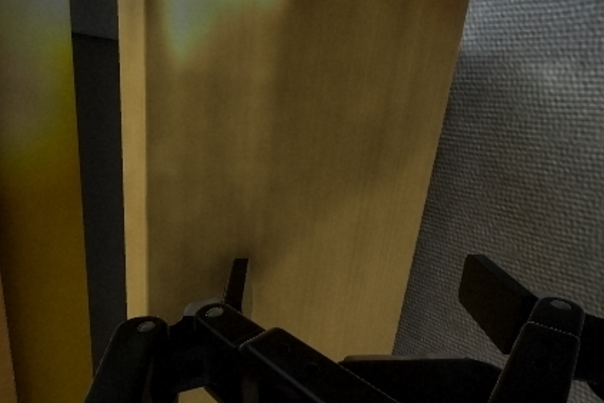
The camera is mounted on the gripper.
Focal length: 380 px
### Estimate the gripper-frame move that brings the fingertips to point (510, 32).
Right by 23.6 cm, up by 12.4 cm, forward by 35.1 cm

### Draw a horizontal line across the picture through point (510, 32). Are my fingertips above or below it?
Below

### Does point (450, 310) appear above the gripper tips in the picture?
No

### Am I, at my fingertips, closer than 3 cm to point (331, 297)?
No

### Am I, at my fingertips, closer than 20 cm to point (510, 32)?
No

